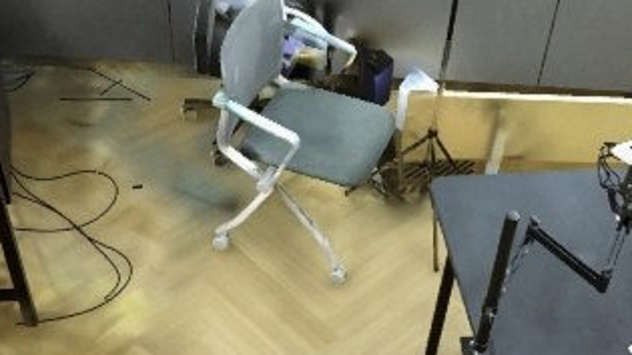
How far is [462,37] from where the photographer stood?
12.606 ft

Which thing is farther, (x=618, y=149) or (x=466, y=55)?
(x=466, y=55)

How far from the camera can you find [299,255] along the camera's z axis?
325.3 cm

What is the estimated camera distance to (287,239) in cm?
331.2

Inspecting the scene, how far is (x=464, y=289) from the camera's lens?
217.5cm

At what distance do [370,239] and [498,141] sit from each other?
2.066 ft

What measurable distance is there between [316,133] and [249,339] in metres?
0.720

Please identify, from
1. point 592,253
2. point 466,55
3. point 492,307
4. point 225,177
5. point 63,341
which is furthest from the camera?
point 466,55

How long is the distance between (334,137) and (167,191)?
30.49 inches

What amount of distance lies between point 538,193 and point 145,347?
4.417 feet

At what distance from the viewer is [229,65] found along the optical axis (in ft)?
9.260

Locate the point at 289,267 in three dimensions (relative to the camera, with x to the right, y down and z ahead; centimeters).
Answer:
(-9.0, 32.0, 320.8)

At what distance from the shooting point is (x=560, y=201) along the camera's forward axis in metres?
2.432

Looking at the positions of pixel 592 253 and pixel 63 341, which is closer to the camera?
pixel 592 253

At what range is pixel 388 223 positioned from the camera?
3394 millimetres

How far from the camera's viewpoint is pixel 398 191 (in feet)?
11.593

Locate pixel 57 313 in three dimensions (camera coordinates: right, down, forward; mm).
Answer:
(-831, 444, 3023)
